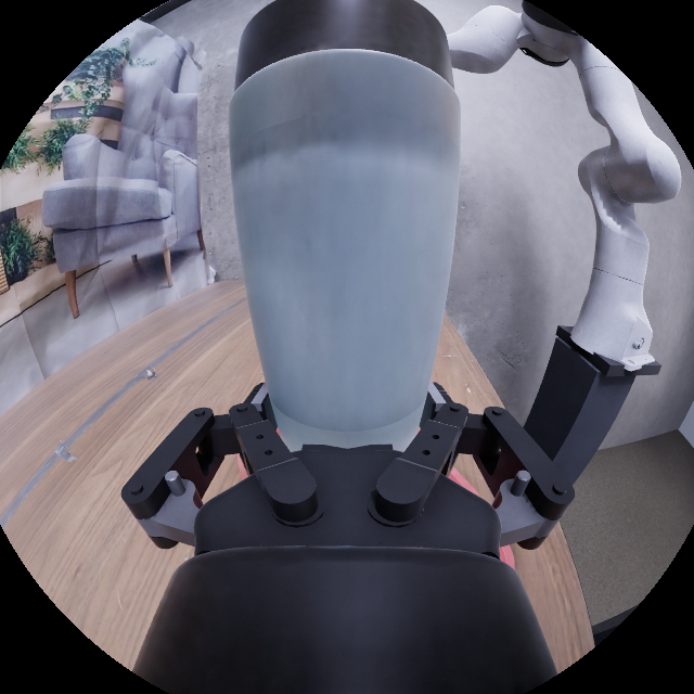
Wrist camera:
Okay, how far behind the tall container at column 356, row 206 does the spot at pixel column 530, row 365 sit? It's 83.9 cm deeper.
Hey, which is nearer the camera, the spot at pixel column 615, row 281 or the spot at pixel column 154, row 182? Should be the spot at pixel column 615, row 281.
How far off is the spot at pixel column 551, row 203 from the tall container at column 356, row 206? It comes to 102.2 cm.
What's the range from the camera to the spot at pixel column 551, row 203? It's about 64.2 cm away.
